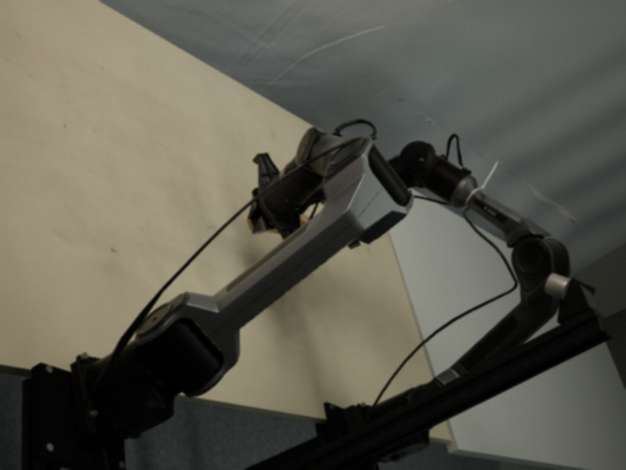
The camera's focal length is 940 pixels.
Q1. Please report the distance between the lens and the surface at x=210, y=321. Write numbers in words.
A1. one hundred two centimetres

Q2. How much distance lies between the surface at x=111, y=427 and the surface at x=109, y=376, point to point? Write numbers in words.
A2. six centimetres

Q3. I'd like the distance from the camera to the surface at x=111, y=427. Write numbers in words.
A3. one hundred four centimetres

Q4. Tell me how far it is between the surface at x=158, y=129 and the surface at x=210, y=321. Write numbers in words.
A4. fifty-nine centimetres

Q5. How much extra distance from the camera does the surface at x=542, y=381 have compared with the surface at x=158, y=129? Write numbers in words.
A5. ninety-four centimetres

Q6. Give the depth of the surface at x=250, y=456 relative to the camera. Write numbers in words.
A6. two hundred fifty-nine centimetres

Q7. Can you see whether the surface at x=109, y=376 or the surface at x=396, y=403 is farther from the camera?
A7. the surface at x=396, y=403

